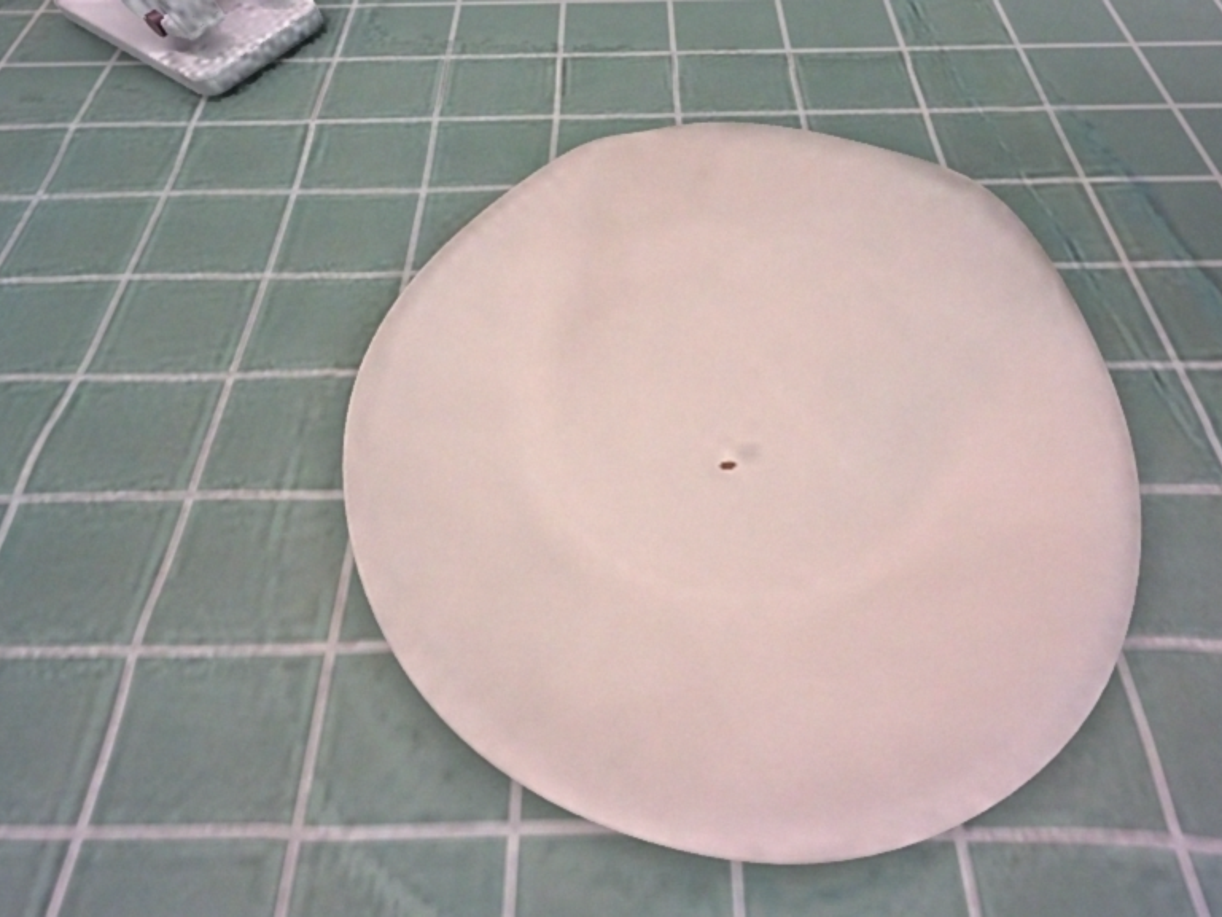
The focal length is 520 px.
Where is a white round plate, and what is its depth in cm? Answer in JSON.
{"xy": [716, 344], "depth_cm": 15.5}
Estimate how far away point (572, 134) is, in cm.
19.6
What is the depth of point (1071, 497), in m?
0.129
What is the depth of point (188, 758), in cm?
11.6
